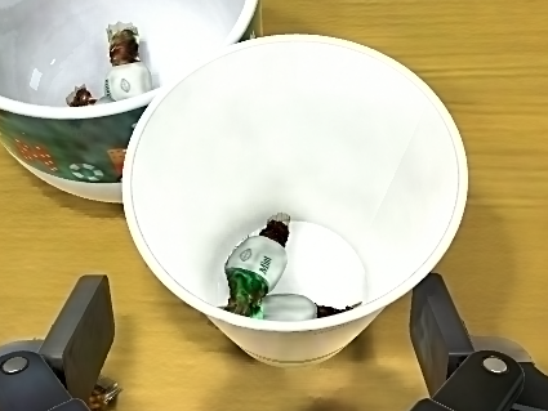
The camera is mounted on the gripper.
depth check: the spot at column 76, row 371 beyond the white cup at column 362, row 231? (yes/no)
No.
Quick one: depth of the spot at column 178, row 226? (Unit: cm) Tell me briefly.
Looks like 19.2 centimeters.
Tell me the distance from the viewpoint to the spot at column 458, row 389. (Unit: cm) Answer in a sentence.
Its depth is about 11.3 centimeters.
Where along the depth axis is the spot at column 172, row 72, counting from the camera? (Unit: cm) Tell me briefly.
Somewhere near 29.3 centimeters.
